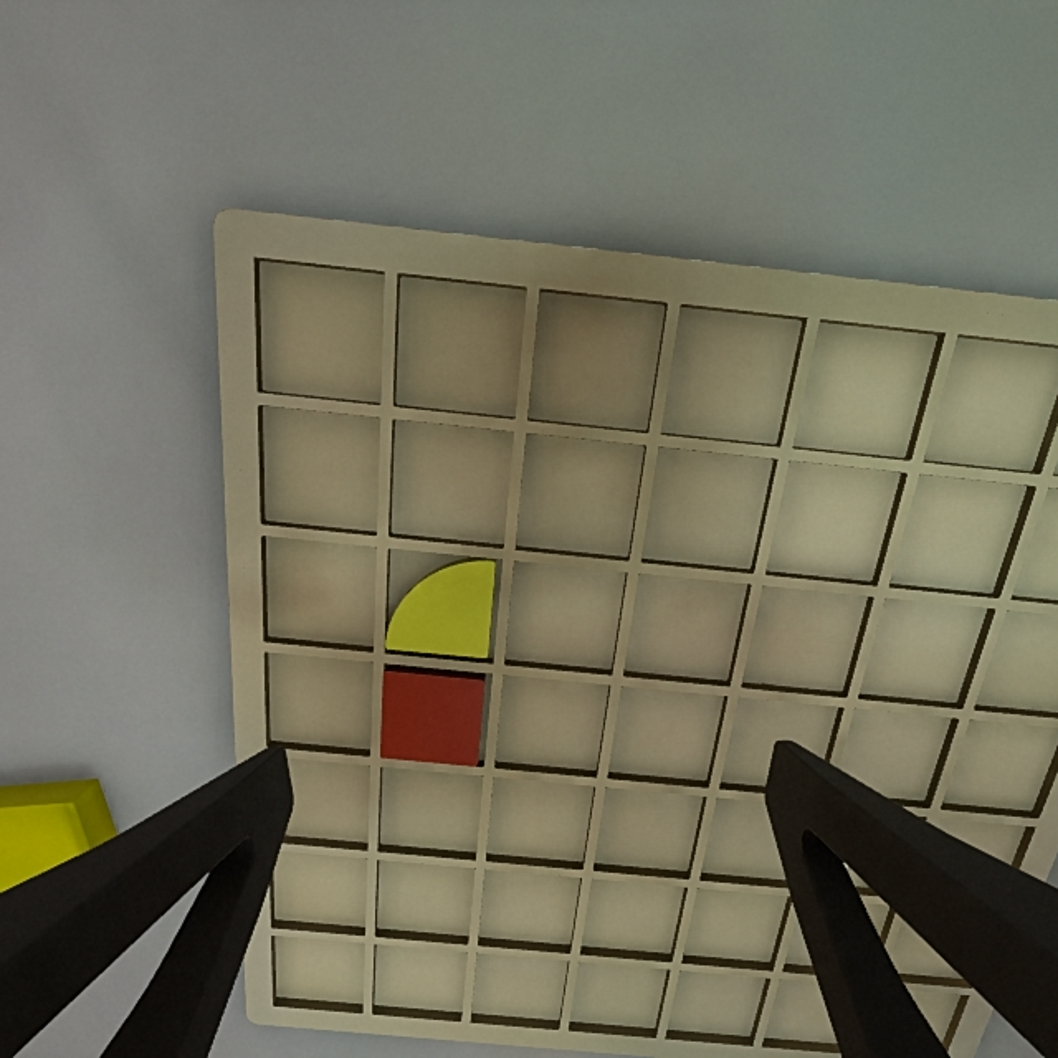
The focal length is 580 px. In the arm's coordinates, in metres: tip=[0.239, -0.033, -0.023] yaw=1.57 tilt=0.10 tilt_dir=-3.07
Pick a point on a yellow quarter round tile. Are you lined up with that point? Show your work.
Yellow quarter round tile: pixel (432, 614)
Going straight down, the gripper lands at: (533, 672)
Gap right in the picture ≈ -0.024 m
Gap up in the picture ≈ 0.016 m
Picture right, in the arm's axes = (cos(yaw), sin(yaw)) = (cos(1.57), sin(1.57)) = (0.001, 1.000)
Picture up, in the arm's axes = (-sin(yaw), cos(yaw)) = (-1.000, 0.001)
Move = gap right × picture right + gap up × picture up = -0.024 × (0.001, 1.000) + 0.016 × (-1.000, 0.001) = (-0.016, -0.024) m
Goal = tip + move = (0.239, -0.033) + (-0.016, -0.024) = (0.223, -0.057) m
Distance to move = √((-0.016)² + (-0.024)²) = 0.029 m
Lined up (within 0.02 m)? 0.029 ≥ 0.02, so no
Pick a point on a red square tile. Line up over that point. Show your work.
Red square tile: pixel (437, 721)
Going straight down, the gripper lands at: (533, 672)
Gap right in the picture ≈ -0.024 m
Gap up in the picture ≈ -0.013 m
Picture right, in the arm's axes = (cos(yaw), sin(yaw)) = (cos(1.57), sin(1.57)) = (0.001, 1.000)
Picture up, in the arm's axes = (-sin(yaw), cos(yaw)) = (-1.000, 0.001)
Move = gap right × picture right + gap up × picture up = -0.024 × (0.001, 1.000) + (-0.013) × (-1.000, 0.001) = (0.013, -0.024) m
Goal = tip + move = (0.239, -0.033) + (0.013, -0.024) = (0.252, -0.057) m
Distance to move = √(0.013² + (-0.024)²) = 0.027 m
Already lined up (within 0.02 m)? 0.027 ≥ 0.02, so no
